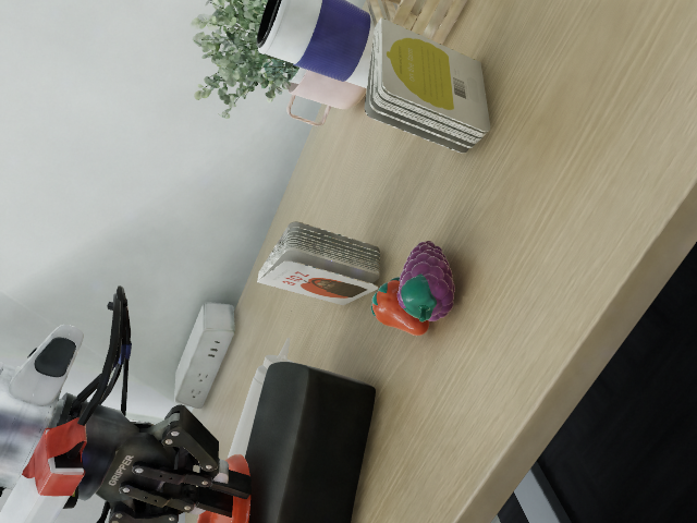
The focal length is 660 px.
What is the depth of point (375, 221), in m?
0.714
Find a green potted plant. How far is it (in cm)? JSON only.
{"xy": [242, 62], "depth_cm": 84.0}
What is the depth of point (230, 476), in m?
0.590
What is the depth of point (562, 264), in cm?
41.7
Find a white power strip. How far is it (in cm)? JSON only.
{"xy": [210, 352], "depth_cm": 115.7}
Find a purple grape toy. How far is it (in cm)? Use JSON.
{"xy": [419, 270], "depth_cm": 50.6}
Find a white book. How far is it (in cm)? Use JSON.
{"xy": [435, 75], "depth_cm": 54.5}
